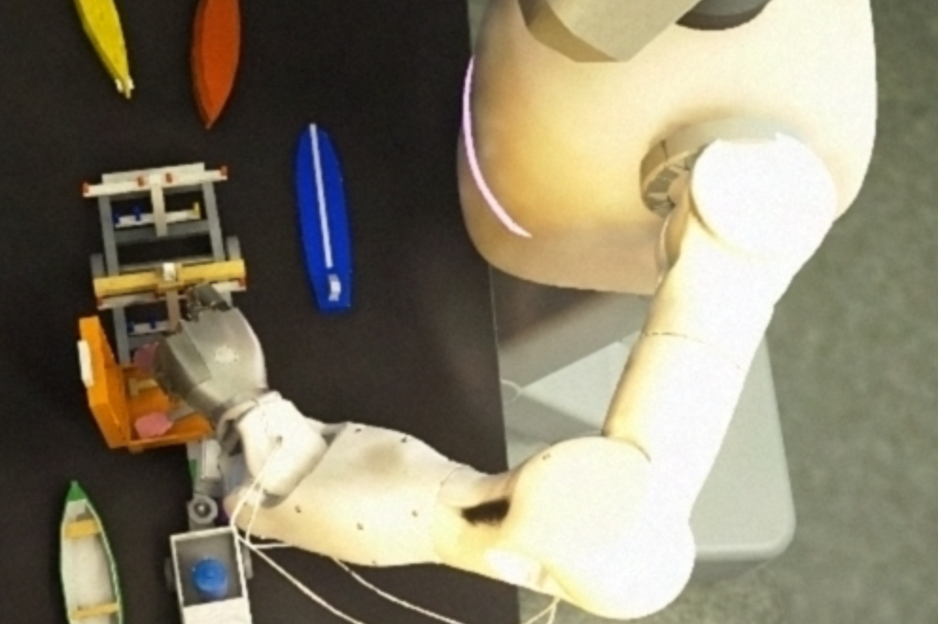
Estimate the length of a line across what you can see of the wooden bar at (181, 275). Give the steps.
Physical size ≈ 15.0 cm
Edges: (94, 290), (243, 266)
Apparent size = √((243 - 94)² + (290 - 266)²) = 151 px
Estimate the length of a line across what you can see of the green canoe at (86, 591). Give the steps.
Physical size ≈ 5.6 cm
Edges: (64, 595), (118, 586)
Apparent size = √((118 - 64)² + (595 - 586)²) = 55 px
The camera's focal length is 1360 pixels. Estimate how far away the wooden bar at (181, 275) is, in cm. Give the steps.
Depth = focal length × physical size / apparent size = 1360 × 15.0 / 151 = 135.1 cm
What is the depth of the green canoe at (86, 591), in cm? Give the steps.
Depth = focal length × physical size / apparent size = 1360 × 5.6 / 55 = 138.5 cm
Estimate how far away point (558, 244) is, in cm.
133.7
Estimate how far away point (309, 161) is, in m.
1.63
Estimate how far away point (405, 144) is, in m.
1.66
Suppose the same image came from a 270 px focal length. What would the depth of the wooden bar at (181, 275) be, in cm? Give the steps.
Depth = focal length × physical size / apparent size = 270 × 15.0 / 151 = 26.8 cm
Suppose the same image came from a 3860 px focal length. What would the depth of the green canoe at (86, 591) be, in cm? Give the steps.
Depth = focal length × physical size / apparent size = 3860 × 5.6 / 55 = 393.0 cm
